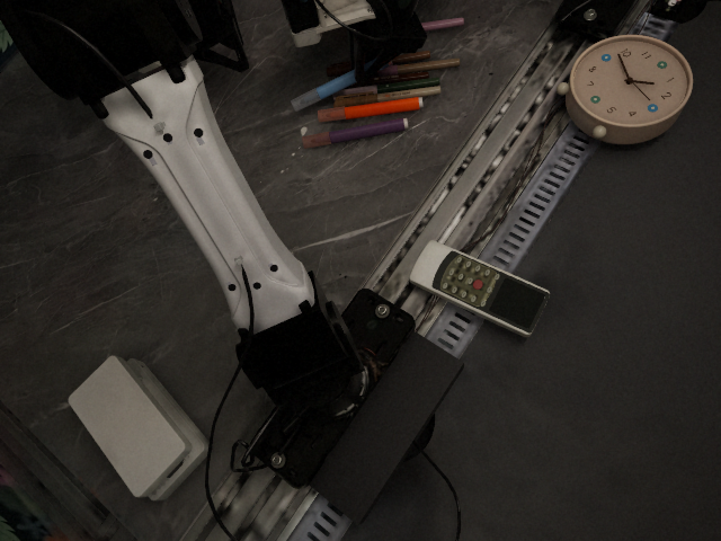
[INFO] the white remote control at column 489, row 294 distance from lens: 54.7 centimetres
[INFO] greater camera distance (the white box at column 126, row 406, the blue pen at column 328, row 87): The blue pen
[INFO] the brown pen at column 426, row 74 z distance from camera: 68.0 centimetres
